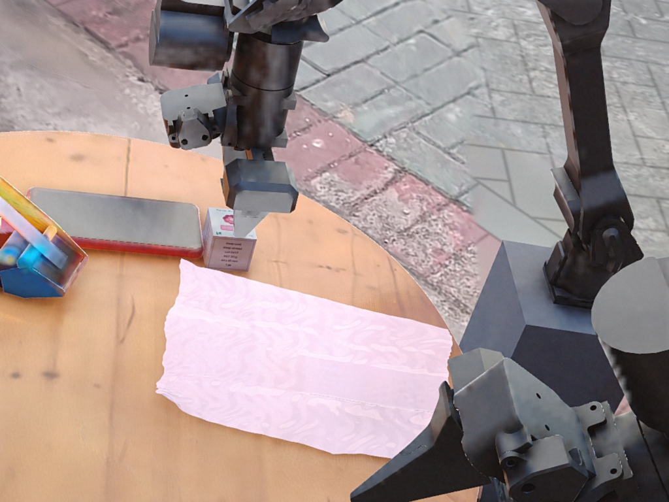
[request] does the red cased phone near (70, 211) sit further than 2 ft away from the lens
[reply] Yes.
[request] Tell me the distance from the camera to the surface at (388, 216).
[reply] 7.6 ft.
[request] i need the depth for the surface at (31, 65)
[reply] 8.0 ft.
